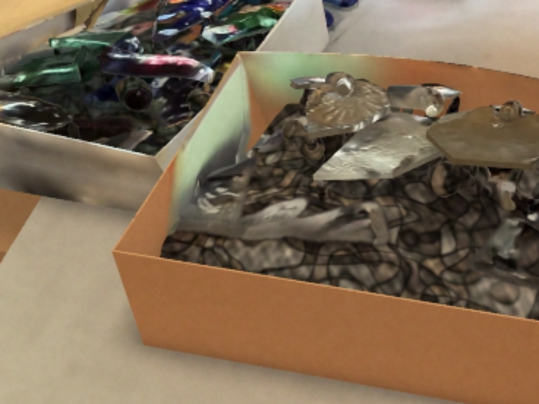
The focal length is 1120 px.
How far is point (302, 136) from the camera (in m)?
0.886
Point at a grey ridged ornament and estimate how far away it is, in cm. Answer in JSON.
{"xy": [325, 104], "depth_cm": 89.7}
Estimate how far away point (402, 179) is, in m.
0.896
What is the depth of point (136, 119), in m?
0.999
